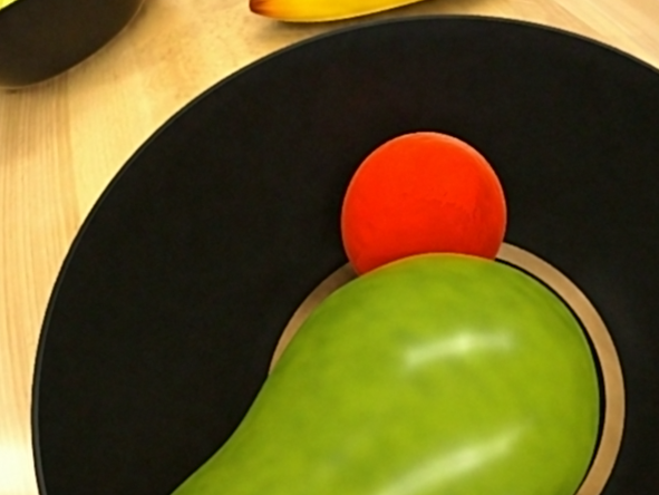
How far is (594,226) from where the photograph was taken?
133 mm

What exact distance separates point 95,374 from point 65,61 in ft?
0.686

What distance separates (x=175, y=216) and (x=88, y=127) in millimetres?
128

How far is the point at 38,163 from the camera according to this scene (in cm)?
20.1

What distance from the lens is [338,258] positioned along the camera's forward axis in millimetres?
154

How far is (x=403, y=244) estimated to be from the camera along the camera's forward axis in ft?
0.349

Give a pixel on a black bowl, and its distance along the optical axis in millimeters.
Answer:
(51,17), 191 millimeters

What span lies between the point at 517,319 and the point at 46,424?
0.279ft

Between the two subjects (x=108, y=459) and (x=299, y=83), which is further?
(x=299, y=83)

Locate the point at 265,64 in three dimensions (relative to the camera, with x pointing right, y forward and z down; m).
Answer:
(-0.016, 0.115, -0.046)

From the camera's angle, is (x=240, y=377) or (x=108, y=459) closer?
(x=108, y=459)

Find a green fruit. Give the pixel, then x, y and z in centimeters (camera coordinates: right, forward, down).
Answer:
[362, 450], at (0.5, 6.1, 2.8)

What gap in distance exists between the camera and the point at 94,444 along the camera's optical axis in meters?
0.086

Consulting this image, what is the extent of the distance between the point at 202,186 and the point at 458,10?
170mm

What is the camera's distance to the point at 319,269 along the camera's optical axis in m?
0.152

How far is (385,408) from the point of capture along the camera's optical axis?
0.063 m

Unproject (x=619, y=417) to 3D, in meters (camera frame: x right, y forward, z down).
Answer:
(0.083, 0.116, 0.051)

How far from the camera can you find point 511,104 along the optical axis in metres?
0.128

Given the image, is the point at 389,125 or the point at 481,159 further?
the point at 389,125
